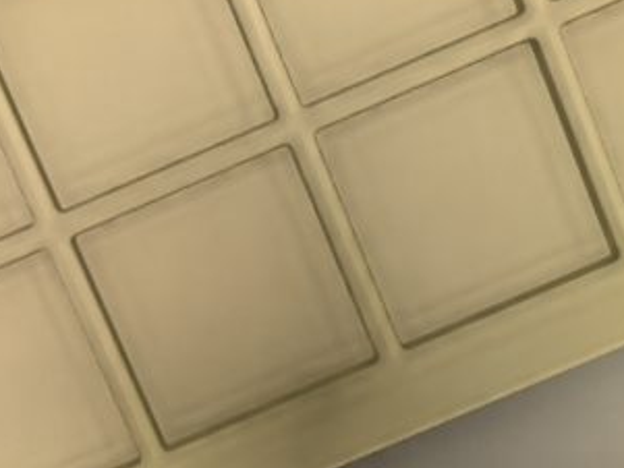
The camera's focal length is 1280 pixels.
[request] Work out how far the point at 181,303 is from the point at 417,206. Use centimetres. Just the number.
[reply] 2.9
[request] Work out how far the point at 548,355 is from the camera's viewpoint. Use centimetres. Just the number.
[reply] 14.6
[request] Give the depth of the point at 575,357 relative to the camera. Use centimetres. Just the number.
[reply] 14.6
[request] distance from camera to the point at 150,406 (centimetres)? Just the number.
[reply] 14.6
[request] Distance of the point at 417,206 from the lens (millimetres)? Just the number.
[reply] 146
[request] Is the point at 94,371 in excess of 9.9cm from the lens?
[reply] yes
